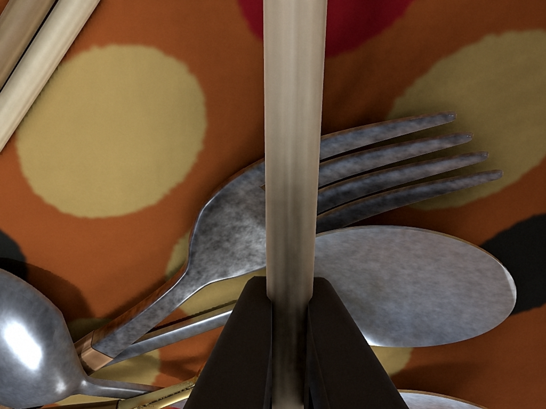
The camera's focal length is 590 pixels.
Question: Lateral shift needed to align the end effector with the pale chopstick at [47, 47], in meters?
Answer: left by 0.04 m

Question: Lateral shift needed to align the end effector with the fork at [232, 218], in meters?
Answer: left by 0.01 m

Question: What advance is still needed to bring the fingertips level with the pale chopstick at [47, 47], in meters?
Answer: approximately 0.03 m

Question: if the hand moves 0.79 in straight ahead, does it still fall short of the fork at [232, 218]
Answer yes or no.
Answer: yes

